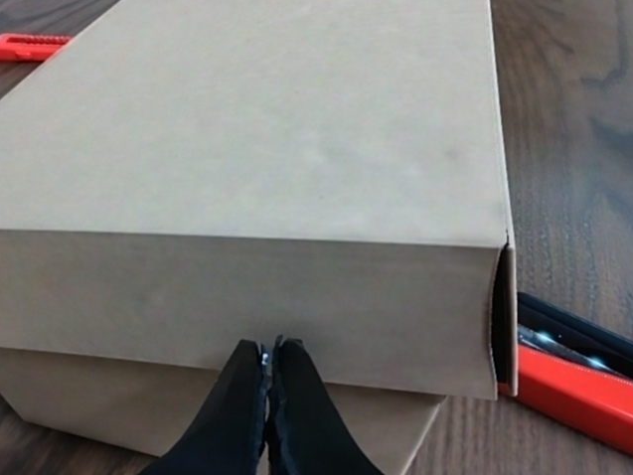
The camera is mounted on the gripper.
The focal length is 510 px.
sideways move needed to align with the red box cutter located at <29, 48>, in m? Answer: 0.182 metres left.
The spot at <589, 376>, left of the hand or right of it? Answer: Right.
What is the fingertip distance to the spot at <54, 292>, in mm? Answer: 49 millimetres.
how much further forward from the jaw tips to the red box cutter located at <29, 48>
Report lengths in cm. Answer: 31.7 centimetres.
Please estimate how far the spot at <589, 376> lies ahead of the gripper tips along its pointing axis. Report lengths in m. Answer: 0.066 metres.
